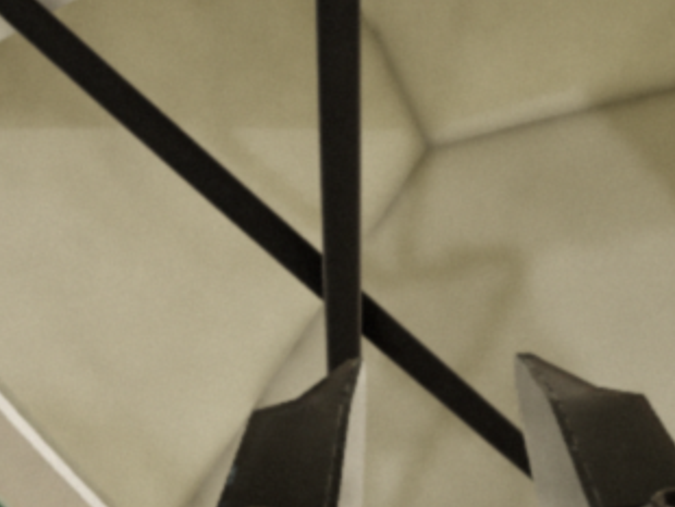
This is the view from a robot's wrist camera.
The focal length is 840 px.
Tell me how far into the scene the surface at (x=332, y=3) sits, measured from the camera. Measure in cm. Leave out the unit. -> 18.5
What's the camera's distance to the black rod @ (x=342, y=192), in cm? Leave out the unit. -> 21.2
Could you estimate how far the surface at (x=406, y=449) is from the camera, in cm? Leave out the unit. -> 36.6
